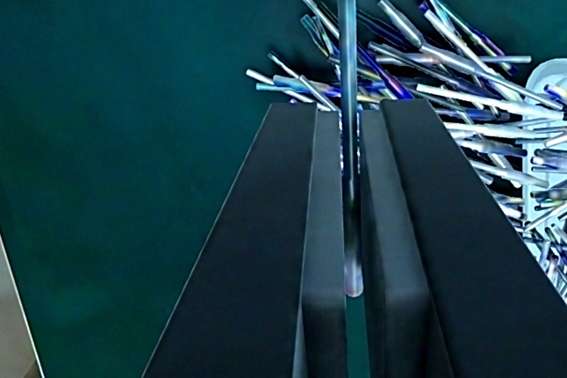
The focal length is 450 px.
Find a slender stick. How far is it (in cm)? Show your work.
Location: (465, 86)
Edges: (368, 44), (497, 100)
Apparent size = √((497 - 368)² + (100 - 44)²) = 141 px
Real size ≈ 4.8 cm
Distance from the camera = focal length × real size / apparent size = 450 × 4.8 / 141 = 15.3 cm
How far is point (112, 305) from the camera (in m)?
0.206
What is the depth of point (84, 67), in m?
0.159
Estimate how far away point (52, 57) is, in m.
0.158
